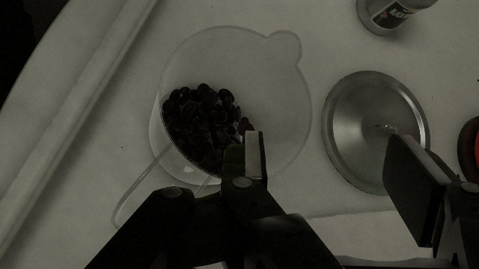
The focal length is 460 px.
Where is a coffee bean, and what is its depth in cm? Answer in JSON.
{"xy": [212, 94], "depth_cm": 29.2}
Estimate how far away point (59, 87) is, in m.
0.286
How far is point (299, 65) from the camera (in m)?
0.342
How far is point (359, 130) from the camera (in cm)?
34.1
